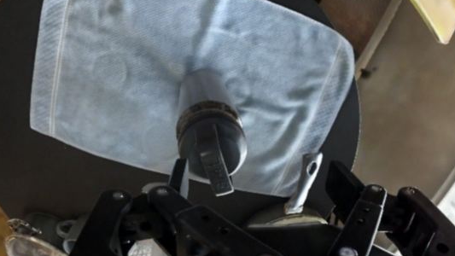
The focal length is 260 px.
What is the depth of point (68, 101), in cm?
49.3
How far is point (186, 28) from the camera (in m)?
0.469
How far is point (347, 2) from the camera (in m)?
1.208
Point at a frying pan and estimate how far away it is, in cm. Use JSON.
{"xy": [293, 203], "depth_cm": 55.4}
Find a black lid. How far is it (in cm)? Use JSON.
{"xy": [220, 136], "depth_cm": 26.5}
